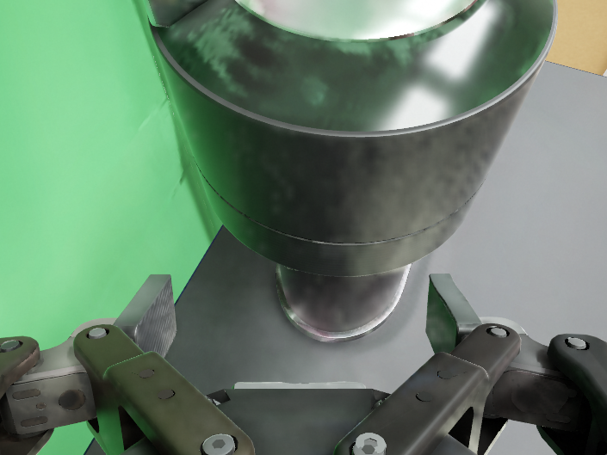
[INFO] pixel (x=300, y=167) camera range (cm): 15.0
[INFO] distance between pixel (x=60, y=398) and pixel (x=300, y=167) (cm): 8.8
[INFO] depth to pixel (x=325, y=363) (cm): 39.7
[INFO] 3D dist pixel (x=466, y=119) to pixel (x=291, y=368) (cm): 30.0
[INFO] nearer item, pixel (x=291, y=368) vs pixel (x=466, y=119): pixel (x=466, y=119)
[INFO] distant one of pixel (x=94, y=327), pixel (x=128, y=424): pixel (x=94, y=327)
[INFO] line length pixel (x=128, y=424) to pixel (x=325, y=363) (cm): 30.5
